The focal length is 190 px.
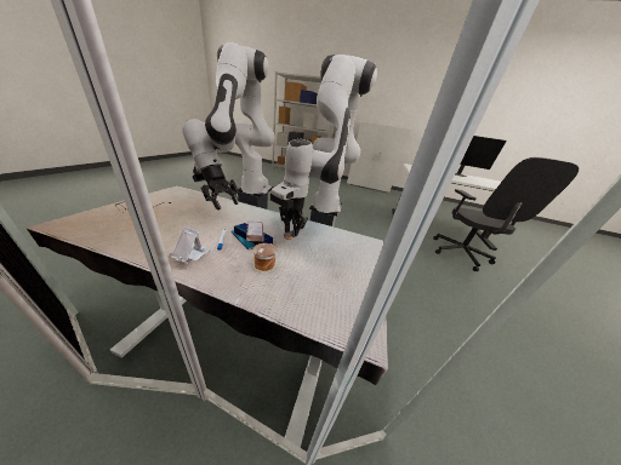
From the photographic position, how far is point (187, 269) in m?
0.626

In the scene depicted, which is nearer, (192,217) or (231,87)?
(231,87)

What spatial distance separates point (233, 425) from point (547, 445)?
142.0 centimetres

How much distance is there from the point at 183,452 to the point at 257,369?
35.8 centimetres

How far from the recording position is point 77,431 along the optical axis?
2.433 ft

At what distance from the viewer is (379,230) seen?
99.91 inches

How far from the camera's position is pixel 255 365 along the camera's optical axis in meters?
1.014

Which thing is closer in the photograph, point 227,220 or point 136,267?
point 136,267

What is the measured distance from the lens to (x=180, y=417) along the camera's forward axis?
812 mm

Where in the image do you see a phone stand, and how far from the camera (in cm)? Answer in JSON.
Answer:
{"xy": [189, 240], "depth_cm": 63.8}

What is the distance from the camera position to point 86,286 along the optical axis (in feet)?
4.192

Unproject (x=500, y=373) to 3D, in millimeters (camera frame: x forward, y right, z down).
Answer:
(1146, 1116, 831)

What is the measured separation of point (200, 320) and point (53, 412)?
0.571 m

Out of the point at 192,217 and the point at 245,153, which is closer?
the point at 192,217

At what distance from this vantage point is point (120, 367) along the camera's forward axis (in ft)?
3.052

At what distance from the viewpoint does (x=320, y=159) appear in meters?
0.662

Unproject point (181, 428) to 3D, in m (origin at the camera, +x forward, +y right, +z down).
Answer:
(0.786, -0.521, 0.790)

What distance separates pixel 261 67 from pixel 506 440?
2.000 m
